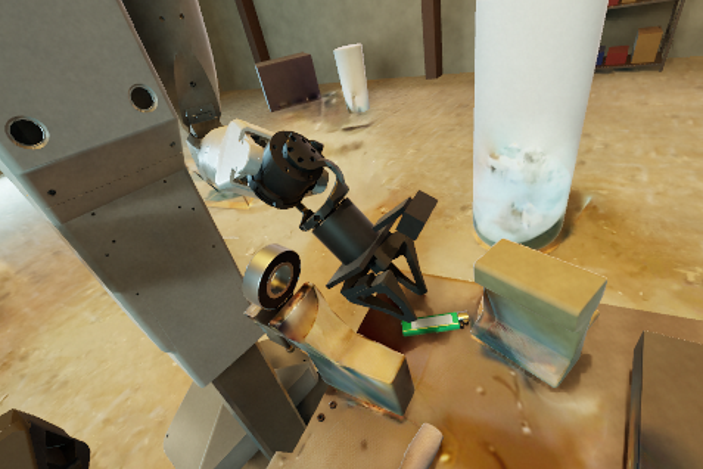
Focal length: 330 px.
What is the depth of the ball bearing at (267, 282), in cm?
30.9
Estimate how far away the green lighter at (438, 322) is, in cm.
39.9
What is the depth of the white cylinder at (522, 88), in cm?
138.0
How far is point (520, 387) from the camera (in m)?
0.34
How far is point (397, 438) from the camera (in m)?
0.34
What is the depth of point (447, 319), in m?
0.41
